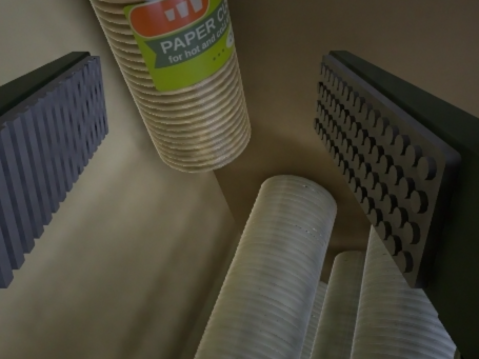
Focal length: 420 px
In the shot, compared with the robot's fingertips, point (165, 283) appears lower.
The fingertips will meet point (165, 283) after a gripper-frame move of 3.0 cm to the left, 14.8 cm down and 9.0 cm forward.
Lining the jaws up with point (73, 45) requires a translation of 5.9 cm to the left and 0.2 cm up.
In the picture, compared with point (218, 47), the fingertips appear lower.
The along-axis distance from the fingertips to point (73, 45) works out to 6.5 cm.
